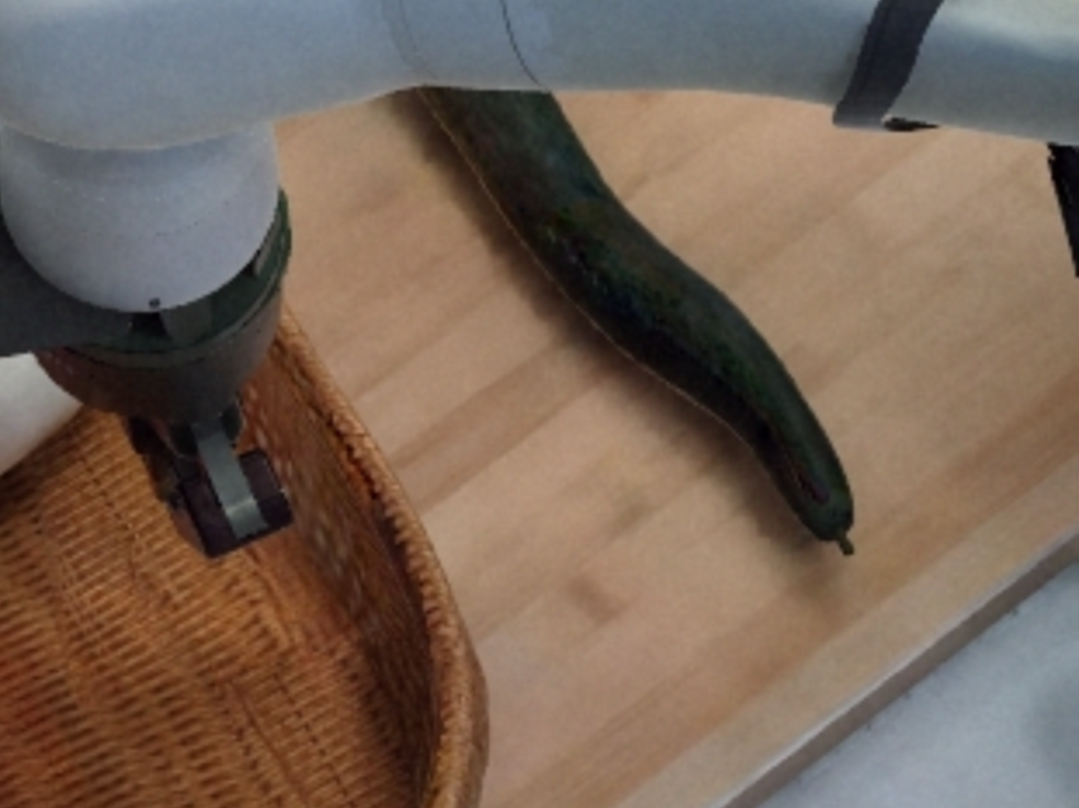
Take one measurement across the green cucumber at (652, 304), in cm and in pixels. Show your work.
Physical size ≈ 3.6 cm
Edge pixels: (610, 341), (693, 269)
Apparent size = sqrt((693 - 610)^2 + (341 - 269)^2) = 110 px
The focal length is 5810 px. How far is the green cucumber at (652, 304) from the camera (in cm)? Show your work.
Depth = focal length * physical size / apparent size = 5810 * 3.6 / 110 = 190.1 cm
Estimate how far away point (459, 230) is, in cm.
193.1
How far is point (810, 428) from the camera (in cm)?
182.5
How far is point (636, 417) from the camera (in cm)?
187.9
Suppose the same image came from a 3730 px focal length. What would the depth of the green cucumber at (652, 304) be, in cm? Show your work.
Depth = focal length * physical size / apparent size = 3730 * 3.6 / 110 = 122.1 cm
